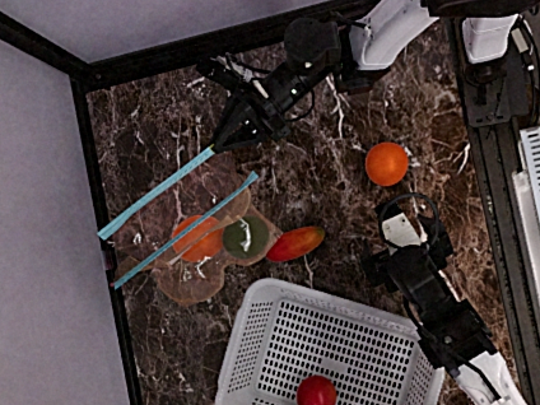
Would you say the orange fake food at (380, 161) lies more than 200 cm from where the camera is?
no

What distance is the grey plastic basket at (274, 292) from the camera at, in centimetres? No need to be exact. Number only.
94

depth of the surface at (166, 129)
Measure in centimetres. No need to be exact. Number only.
106

